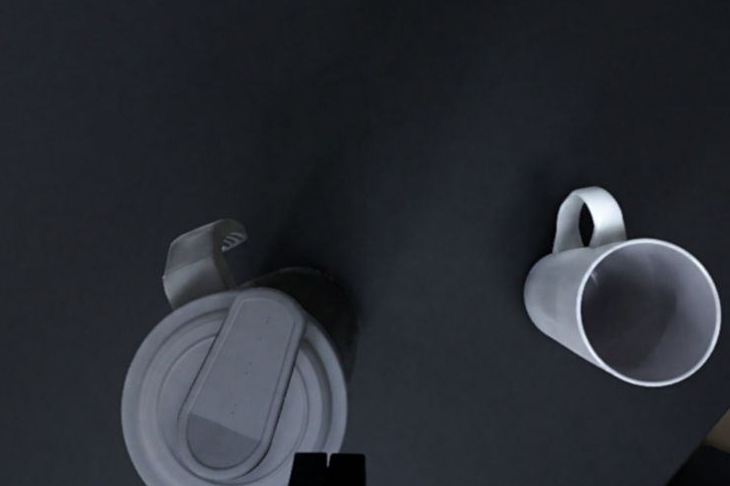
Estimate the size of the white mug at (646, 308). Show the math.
Actual size ≈ 12.4 cm
Endpoints: (553, 247), (711, 352)
Size in the image = √((711 - 553)² + (352 - 247)²) = 190 px
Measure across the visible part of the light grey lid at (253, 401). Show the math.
Actual size ≈ 8.7 cm
Endpoints: (125, 445), (345, 371)
Size in the image = √((345 - 125)² + (445 - 371)²) = 232 px
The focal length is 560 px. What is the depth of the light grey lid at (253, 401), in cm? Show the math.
Depth = focal length · actual size / size in the image = 560 · 8.7 / 232 = 21.0 cm
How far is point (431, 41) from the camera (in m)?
0.469
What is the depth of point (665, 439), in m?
0.435
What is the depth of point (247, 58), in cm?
46.8
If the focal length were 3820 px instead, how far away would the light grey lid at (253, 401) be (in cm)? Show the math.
Depth = focal length · actual size / size in the image = 3820 · 8.7 / 232 = 143.2 cm
